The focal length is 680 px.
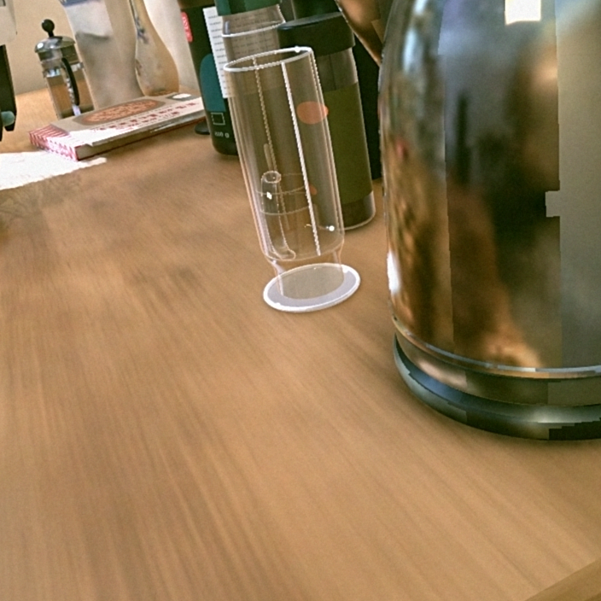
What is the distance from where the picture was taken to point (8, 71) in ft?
2.60

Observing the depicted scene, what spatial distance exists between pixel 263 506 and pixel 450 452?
85 mm

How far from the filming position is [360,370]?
368 mm

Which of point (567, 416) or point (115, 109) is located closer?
point (567, 416)

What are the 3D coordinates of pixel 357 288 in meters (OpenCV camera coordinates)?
(0.038, -0.008, 0.454)

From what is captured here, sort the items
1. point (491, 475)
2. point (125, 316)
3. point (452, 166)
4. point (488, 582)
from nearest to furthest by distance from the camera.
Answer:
point (488, 582)
point (452, 166)
point (491, 475)
point (125, 316)

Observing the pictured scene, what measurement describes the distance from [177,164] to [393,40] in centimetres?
60.6

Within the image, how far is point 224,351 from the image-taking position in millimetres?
413

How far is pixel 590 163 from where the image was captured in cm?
23.9

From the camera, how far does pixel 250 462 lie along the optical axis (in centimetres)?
31.7

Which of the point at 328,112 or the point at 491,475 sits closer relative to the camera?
the point at 491,475

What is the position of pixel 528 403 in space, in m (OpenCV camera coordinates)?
(0.096, 0.044, 0.288)

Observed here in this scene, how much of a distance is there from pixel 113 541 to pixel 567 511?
185 mm

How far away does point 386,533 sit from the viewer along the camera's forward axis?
26.5 centimetres

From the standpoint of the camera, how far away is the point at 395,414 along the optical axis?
0.33 meters

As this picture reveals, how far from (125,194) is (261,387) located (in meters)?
0.47

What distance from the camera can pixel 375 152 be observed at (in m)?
0.63
